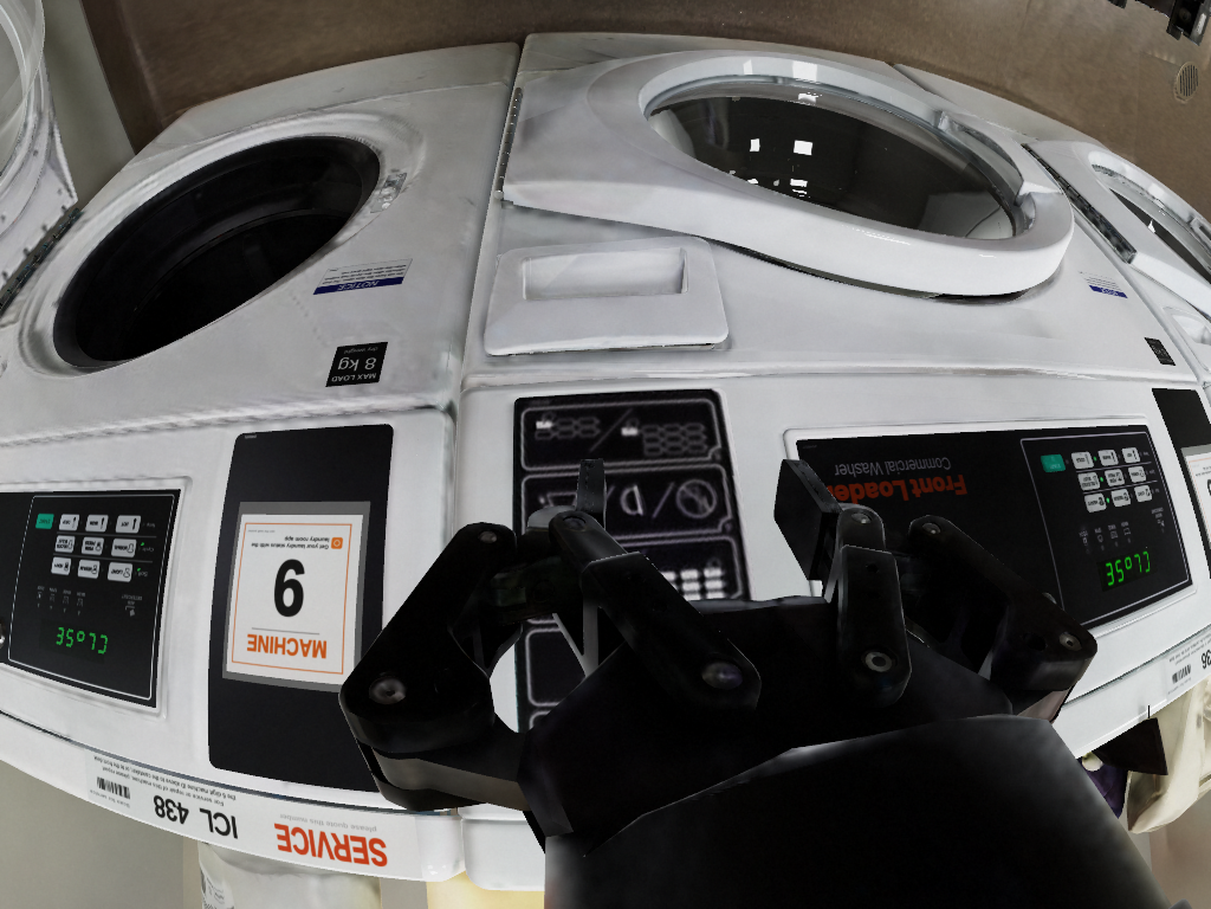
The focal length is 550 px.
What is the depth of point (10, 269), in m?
0.383
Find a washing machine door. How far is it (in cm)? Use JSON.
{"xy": [926, 193], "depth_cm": 55.1}
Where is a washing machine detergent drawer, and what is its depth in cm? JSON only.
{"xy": [621, 290], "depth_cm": 34.6}
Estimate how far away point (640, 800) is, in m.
0.060
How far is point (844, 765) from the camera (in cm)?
4.0
